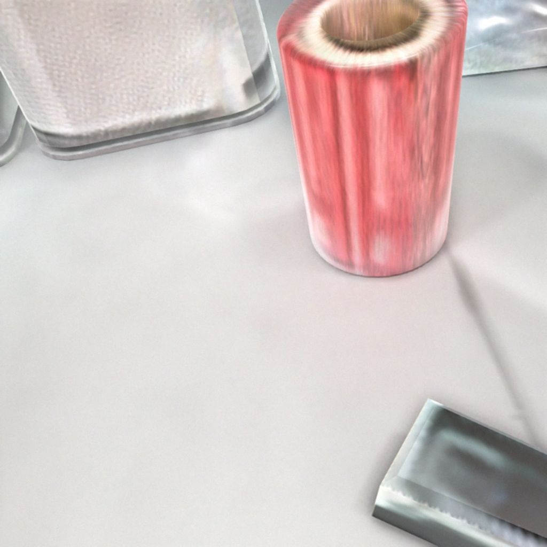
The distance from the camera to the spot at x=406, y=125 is 15.7 centimeters.
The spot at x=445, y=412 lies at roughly 14.6 centimeters from the camera.
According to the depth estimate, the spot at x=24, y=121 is 30.3 centimeters from the camera.
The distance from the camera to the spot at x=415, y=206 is 18.2 centimeters.
